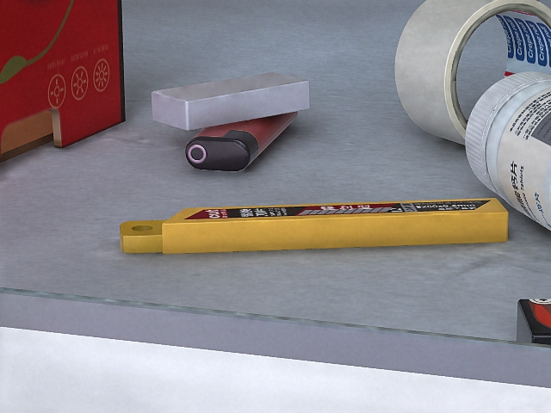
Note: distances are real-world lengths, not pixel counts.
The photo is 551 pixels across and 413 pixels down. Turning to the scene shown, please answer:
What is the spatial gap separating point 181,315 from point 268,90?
277mm

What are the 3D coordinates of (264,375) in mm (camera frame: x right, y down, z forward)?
(-2, 28, 254)

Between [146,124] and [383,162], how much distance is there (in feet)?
0.342

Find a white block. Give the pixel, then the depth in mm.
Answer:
[262,91], 525 mm

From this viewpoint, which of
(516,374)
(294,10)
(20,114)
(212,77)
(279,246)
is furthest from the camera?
(294,10)

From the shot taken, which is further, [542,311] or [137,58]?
[137,58]

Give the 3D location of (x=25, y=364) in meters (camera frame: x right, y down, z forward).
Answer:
(-0.043, 0.027, 0.267)

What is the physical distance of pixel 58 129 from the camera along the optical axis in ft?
1.762

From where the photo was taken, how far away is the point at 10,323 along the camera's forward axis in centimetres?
26.6

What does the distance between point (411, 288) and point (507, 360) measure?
151mm

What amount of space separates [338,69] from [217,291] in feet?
1.006

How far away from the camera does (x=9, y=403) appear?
27.0cm

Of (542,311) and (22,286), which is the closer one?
(542,311)

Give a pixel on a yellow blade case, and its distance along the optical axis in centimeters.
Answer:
[245,227], 42.1 centimeters

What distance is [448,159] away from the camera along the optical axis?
1.712 ft

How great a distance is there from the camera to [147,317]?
258mm

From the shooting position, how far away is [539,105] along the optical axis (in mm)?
426

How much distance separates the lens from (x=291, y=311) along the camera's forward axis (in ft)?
1.232

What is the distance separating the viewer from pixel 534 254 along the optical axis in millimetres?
419
